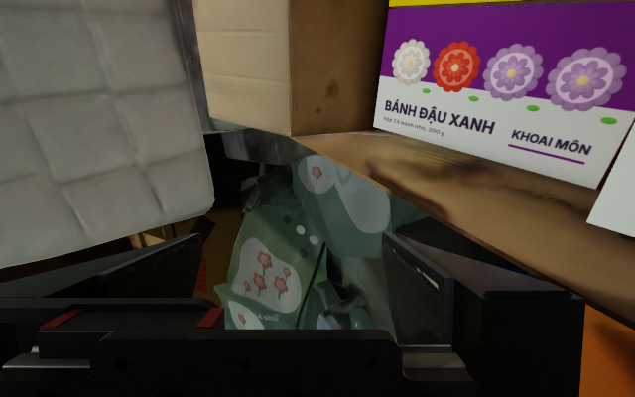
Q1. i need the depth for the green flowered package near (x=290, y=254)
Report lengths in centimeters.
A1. 73.2 centimetres.

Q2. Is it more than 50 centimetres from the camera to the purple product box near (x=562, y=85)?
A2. No.

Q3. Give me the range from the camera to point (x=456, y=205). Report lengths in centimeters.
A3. 24.8 centimetres.

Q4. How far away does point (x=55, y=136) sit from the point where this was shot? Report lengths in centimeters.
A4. 37.7 centimetres.

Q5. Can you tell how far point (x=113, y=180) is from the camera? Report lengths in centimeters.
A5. 41.5 centimetres.

